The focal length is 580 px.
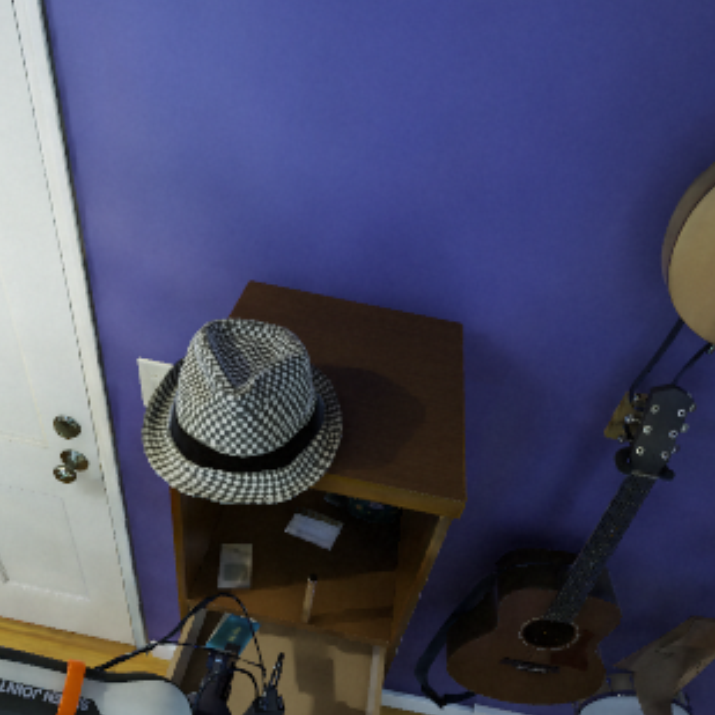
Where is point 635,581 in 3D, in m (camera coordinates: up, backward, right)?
(-0.551, -1.354, 0.657)

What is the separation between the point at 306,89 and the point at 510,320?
48.1 cm

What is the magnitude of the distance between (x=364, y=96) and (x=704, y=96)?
17.30 inches

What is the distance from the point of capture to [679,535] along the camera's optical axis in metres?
1.249

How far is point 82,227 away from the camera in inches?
39.48

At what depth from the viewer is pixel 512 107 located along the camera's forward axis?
0.831 meters

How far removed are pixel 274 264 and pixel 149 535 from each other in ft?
2.948

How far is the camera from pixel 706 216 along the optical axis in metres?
0.769

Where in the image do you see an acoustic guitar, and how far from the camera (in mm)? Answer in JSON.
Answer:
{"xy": [517, 658], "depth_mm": 1272}

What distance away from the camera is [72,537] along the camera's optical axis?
5.039 ft

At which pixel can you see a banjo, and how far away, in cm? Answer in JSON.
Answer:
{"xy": [660, 667], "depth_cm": 132.0}

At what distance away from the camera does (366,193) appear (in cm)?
91.6

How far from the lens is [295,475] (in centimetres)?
64.3

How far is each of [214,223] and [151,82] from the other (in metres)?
0.211

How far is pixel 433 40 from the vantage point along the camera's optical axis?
31.45 inches

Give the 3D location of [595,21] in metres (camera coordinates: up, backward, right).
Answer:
(0.400, -0.770, 0.287)
